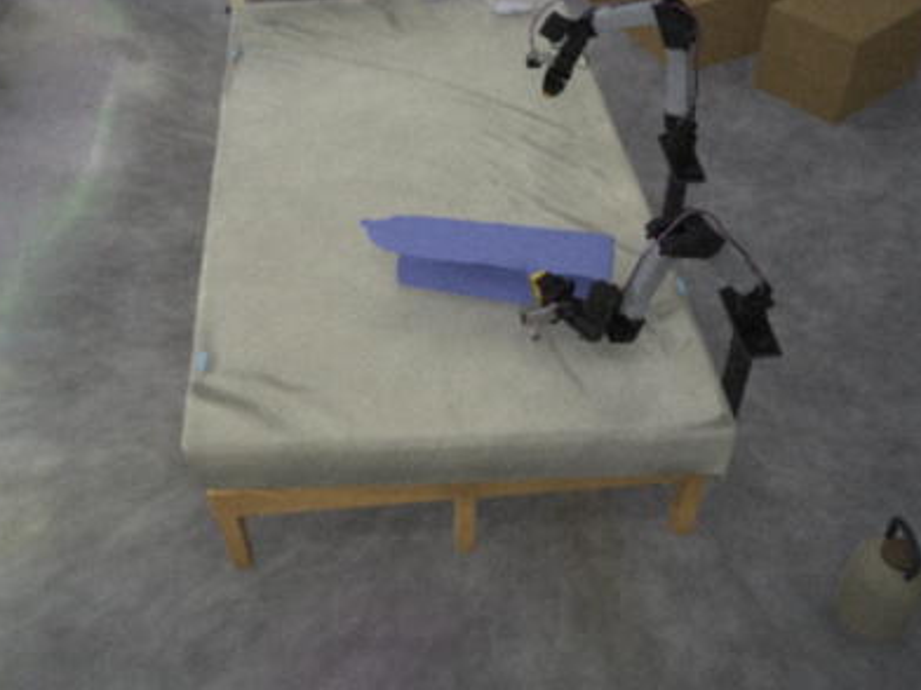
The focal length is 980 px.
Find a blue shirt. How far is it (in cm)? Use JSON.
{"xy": [445, 256], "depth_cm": 222.2}
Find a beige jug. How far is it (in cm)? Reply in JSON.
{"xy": [882, 611], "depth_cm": 206.7}
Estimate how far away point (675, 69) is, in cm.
251.6
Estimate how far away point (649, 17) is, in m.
2.466
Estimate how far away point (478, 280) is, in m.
2.350
